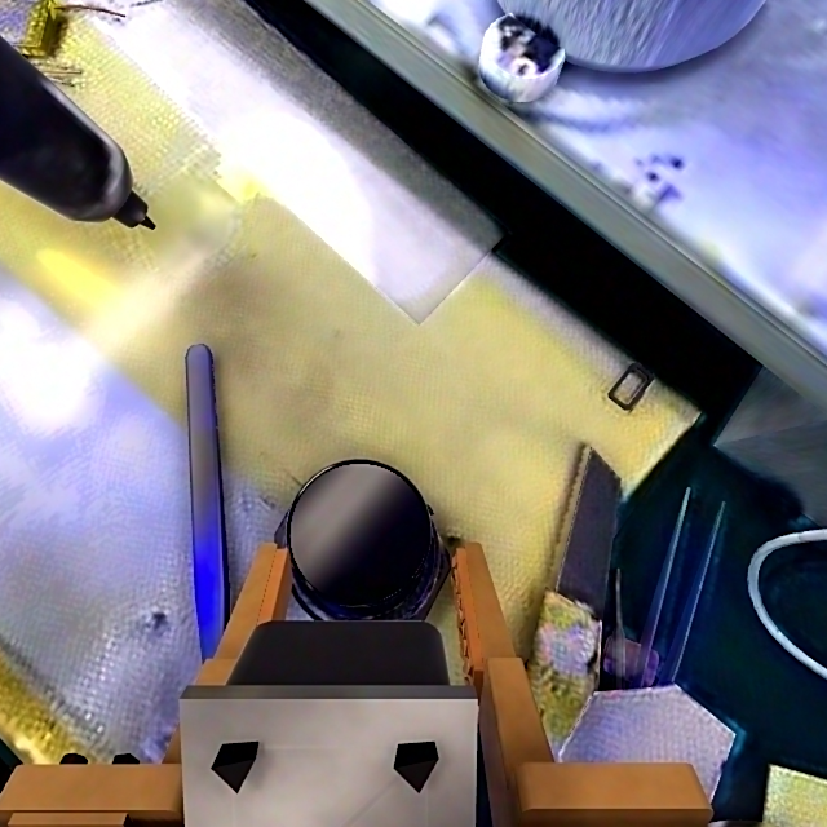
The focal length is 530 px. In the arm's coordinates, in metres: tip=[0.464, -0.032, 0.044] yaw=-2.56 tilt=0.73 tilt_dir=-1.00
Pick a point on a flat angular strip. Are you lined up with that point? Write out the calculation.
Flat angular strip: pixel (574, 649)
Going straight down, the gripper lands at: (373, 558)
Offset right in the picture ≈ 0.061 m
Offset up in the picture ≈ -0.028 m
Picture right, in the arm's axes = (cos(yaw), sin(yaw)) = (cos(-2.56), sin(-2.56)) = (-0.836, -0.549)
Picture up, in the arm's axes = (-sin(yaw), cos(yaw)) = (0.549, -0.836)
Move = offset right * picture right + offset up * picture up = 0.061 * (-0.836, -0.549) + (-0.028) * (0.549, -0.836) = (-0.066, -0.010) m
Goal = tip + move = (0.464, -0.032) + (-0.066, -0.010) = (0.398, -0.042) m
Length of the move = sqrt((-0.066)^2 + (-0.010)^2) = 0.067 m
Lined up (within 0.02 m)? 0.067 >= 0.02, so no
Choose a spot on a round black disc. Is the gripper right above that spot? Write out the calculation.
Round black disc: pixel (343, 520)
Going straight down, the gripper lands at: (373, 558)
Offset right in the picture ≈ -0.010 m
Offset up in the picture ≈ 0.011 m
Picture right, in the arm's axes = (cos(yaw), sin(yaw)) = (cos(-2.56), sin(-2.56)) = (-0.836, -0.549)
Picture up, in the arm's axes = (-sin(yaw), cos(yaw)) = (0.549, -0.836)
Move = offset right * picture right + offset up * picture up = -0.010 * (-0.836, -0.549) + 0.011 * (0.549, -0.836) = (0.014, -0.004) m
Goal = tip + move = (0.464, -0.032) + (0.014, -0.004) = (0.478, -0.036) m
Length of the move = sqrt(0.014^2 + (-0.004)^2) = 0.015 m
Lined up (within 0.02 m)? 0.015 < 0.02, so yes
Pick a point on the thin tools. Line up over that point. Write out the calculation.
Thin tools: pixel (679, 638)
Going straight down, the gripper lands at: (373, 558)
Offset right in the picture ≈ 0.097 m
Offset up in the picture ≈ -0.027 m
Picture right, in the arm's axes = (cos(yaw), sin(yaw)) = (cos(-2.56), sin(-2.56)) = (-0.836, -0.549)
Picture up, in the arm's axes = (-sin(yaw), cos(yaw)) = (0.549, -0.836)
Move = offset right * picture right + offset up * picture up = 0.097 * (-0.836, -0.549) + (-0.027) * (0.549, -0.836) = (-0.096, -0.031) m
Goal = tip + move = (0.464, -0.032) + (-0.096, -0.031) = (0.368, -0.063) m
Length of the move = sqrt((-0.096)^2 + (-0.031)^2) = 0.101 m
Lined up already (within 0.02 m)? 0.101 >= 0.02, so no
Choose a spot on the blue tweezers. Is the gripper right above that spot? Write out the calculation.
Blue tweezers: pixel (207, 463)
Going straight down, the gripper lands at: (373, 558)
Offset right in the picture ≈ -0.056 m
Offset up in the picture ≈ 0.030 m
Picture right, in the arm's axes = (cos(yaw), sin(yaw)) = (cos(-2.56), sin(-2.56)) = (-0.836, -0.549)
Picture up, in the arm's axes = (-sin(yaw), cos(yaw)) = (0.549, -0.836)
Move = offset right * picture right + offset up * picture up = -0.056 * (-0.836, -0.549) + 0.030 * (0.549, -0.836) = (0.063, 0.006) m
Goal = tip + move = (0.464, -0.032) + (0.063, 0.006) = (0.527, -0.026) m
Length of the move = sqrt(0.063^2 + 0.006^2) = 0.063 m
Lined up (within 0.02 m)? 0.063 >= 0.02, so no
